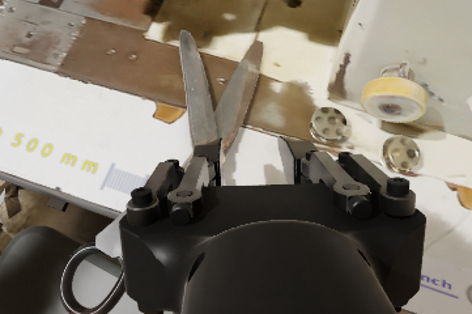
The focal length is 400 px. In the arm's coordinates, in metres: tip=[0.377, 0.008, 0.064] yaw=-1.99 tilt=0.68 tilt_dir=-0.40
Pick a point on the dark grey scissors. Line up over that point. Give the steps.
Dark grey scissors: at (207, 131)
Going straight down, the gripper lands at: (249, 166)
Offset right in the picture ≈ -0.028 m
Offset up in the picture ≈ 0.024 m
Picture right, in the arm's axes = (cos(yaw), sin(yaw)) = (cos(-1.99), sin(-1.99)) = (-0.407, -0.913)
Picture up, in the arm's axes = (-sin(yaw), cos(yaw)) = (0.913, -0.407)
Move = offset right × picture right + offset up × picture up = -0.028 × (-0.407, -0.913) + 0.024 × (0.913, -0.407) = (0.033, 0.016) m
New position = tip + move = (0.377, 0.008) + (0.033, 0.016) = (0.410, 0.024) m
Length of the move = √(0.033² + 0.016²) = 0.037 m
Lined up to begin with (within 0.02 m)? 0.037 ≥ 0.02, so no
